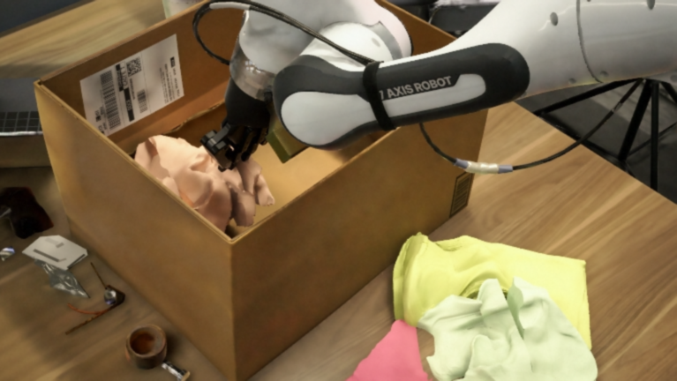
I'm wondering how far the small card at (60, 252) is from the metal bolt at (184, 373). Answer: Close to 0.9 ft.
Find the real distance, not the image one, between the point at (82, 88) and the crumpled plastic packaging at (66, 281). Answer: 0.8 ft
Distance between the point at (663, 91) and the point at (642, 199) please Answer: 4.8 ft or so.
